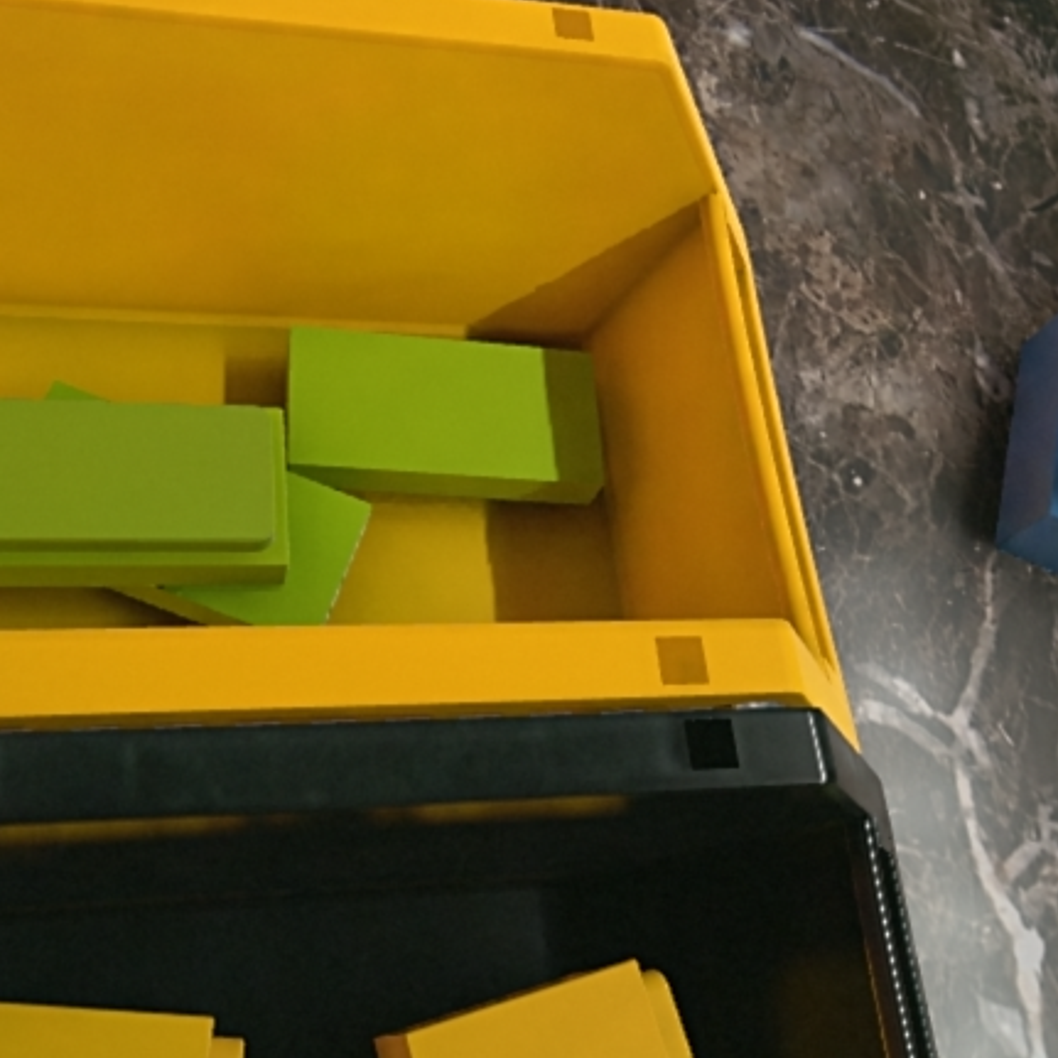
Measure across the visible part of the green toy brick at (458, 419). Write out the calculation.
True size: about 6.3 cm
Endpoints: (287, 404), (598, 432)
Size in pixels = sqrt((598 - 287)^2 + (432 - 404)^2) = 312 px
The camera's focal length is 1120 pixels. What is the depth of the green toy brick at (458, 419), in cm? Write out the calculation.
Depth = focal length * true size / size in pixels = 1120 * 6.3 / 312 = 22.6 cm
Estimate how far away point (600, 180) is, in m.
0.212
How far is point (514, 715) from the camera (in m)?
0.139
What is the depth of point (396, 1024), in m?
0.194
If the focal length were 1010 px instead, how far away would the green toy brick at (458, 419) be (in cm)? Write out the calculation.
Depth = focal length * true size / size in pixels = 1010 * 6.3 / 312 = 20.4 cm
